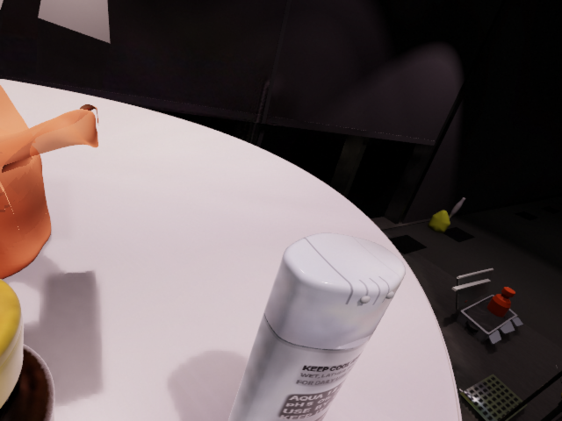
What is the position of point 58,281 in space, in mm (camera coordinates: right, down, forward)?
(-149, 48, 202)

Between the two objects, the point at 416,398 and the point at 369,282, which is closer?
the point at 369,282

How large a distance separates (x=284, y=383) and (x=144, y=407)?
0.10m

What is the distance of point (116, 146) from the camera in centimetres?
45.0

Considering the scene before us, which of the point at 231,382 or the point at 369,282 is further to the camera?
the point at 231,382

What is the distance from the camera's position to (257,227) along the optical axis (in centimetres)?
34.9

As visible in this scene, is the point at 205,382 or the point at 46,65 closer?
the point at 46,65

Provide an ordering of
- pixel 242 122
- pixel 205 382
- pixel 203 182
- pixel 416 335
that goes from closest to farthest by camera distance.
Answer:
pixel 205 382
pixel 416 335
pixel 203 182
pixel 242 122

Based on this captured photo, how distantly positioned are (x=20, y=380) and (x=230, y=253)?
0.22m

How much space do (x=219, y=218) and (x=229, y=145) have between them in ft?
1.11

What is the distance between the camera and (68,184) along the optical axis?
31.6cm

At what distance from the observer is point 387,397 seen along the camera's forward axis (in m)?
0.19

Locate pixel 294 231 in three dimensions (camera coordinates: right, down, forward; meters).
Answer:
(0.017, 0.025, 0.368)

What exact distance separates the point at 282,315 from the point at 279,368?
1.9 cm

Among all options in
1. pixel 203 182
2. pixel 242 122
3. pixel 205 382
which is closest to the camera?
pixel 205 382

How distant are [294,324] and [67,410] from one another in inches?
5.14

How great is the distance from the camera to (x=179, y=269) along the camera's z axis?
0.25 metres

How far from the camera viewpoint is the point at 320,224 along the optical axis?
409mm

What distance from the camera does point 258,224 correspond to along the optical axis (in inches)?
14.00

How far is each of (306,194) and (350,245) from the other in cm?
40.1

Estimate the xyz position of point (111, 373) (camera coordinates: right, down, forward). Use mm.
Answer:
(-89, 86, 159)

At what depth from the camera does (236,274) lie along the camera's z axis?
0.26 m

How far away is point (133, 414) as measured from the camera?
14.5cm
